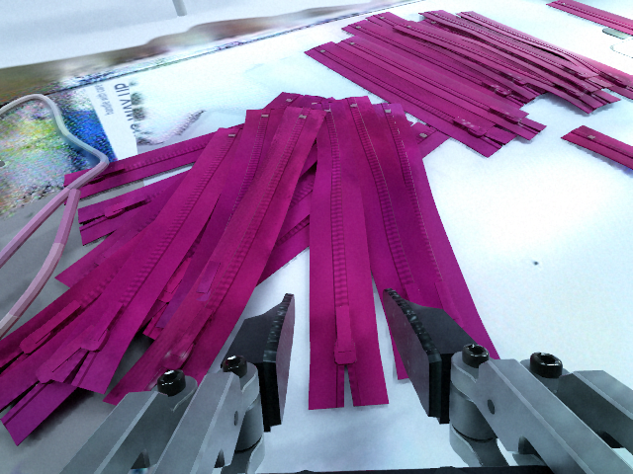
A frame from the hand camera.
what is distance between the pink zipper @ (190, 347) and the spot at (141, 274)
4.9 centimetres or so.
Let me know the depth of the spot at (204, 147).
I'd say 22.9 centimetres.
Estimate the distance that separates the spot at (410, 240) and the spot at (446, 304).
They're about 4.0 centimetres apart.
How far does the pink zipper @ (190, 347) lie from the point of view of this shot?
That's 13.2 centimetres.
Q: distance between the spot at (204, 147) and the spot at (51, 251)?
Just about 11.9 centimetres.
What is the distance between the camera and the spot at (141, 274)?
Estimated at 15.2 centimetres.
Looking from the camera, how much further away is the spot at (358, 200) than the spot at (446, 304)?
Depth difference is 3.9 centimetres.
